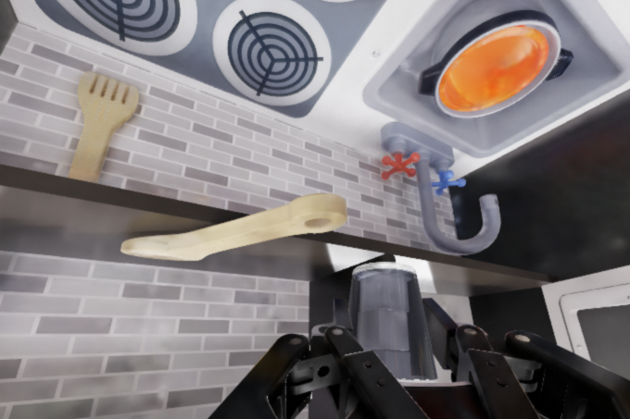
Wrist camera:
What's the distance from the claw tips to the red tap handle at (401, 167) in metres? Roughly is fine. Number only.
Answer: 0.25
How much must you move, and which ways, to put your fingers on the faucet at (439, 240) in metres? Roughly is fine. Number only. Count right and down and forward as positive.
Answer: (0.11, -0.01, 0.18)
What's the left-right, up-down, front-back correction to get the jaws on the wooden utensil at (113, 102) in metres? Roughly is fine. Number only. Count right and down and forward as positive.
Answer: (-0.23, -0.15, 0.13)
